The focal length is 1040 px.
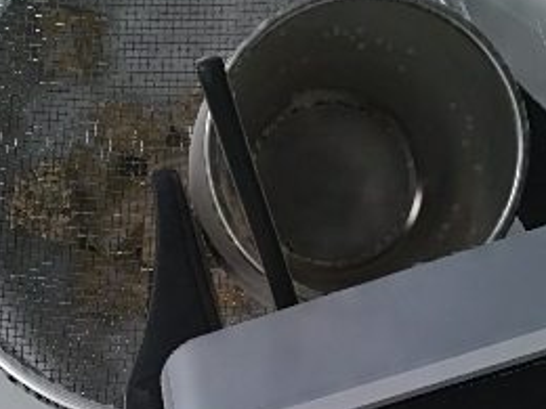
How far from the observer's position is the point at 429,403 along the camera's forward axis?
0.124 meters

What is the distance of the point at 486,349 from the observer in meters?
0.126

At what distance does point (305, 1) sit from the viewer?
0.713ft

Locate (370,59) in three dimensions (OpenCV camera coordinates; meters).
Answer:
(0.025, -0.037, 0.270)

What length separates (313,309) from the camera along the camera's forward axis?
14.0 cm

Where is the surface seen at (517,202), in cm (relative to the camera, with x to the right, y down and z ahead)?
(5.0, 0.0, 21.6)

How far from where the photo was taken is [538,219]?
0.247m

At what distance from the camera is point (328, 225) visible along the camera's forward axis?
28.4 cm

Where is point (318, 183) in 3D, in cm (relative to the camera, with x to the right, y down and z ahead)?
(1.2, -0.5, 28.4)

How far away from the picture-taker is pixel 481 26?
15.35 inches

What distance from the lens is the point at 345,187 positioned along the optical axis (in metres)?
0.285

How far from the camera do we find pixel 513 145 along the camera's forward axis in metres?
0.221
